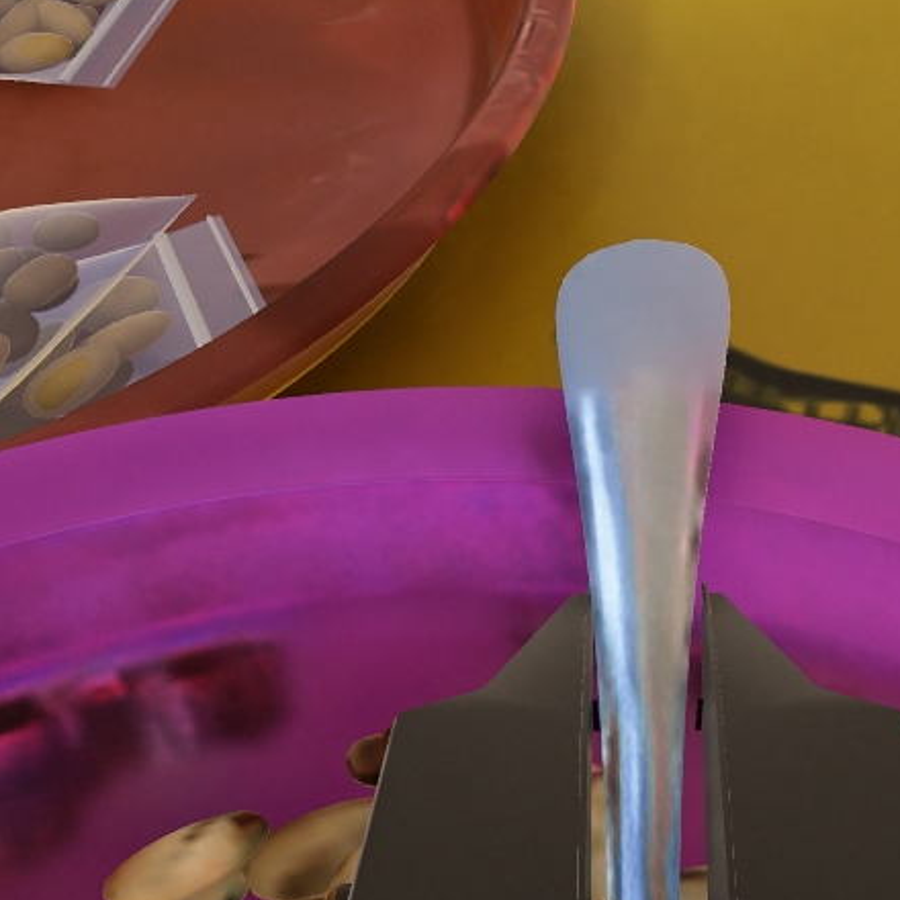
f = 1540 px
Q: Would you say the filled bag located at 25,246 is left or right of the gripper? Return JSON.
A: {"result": "left"}
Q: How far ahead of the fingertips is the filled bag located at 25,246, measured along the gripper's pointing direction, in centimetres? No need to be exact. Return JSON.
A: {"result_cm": 12}
